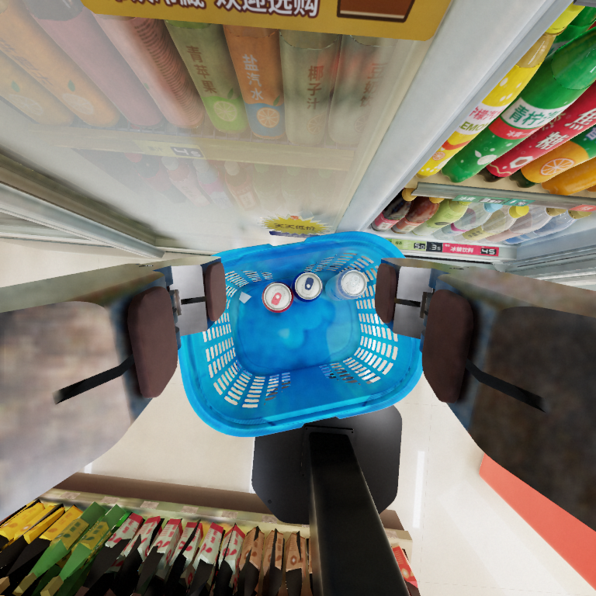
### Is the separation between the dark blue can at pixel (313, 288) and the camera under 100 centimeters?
yep

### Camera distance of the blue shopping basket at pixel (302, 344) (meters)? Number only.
0.645

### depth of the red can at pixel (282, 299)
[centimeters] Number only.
48.3

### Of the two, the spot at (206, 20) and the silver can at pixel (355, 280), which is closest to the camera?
spot at (206, 20)

